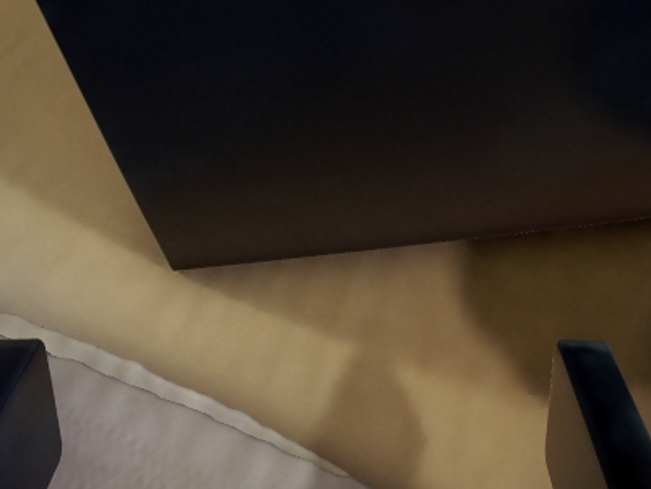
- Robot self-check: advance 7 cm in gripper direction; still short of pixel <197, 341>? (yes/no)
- no
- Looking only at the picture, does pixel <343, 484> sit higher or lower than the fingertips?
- lower
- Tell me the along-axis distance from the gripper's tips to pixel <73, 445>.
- 1.7 cm
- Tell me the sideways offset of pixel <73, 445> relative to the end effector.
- left: 4.4 cm
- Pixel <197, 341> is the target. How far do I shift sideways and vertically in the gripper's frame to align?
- left: 2.5 cm, down: 2.6 cm
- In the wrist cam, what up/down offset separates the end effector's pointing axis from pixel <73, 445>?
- down: 3.2 cm
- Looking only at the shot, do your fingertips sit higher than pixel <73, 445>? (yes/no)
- yes
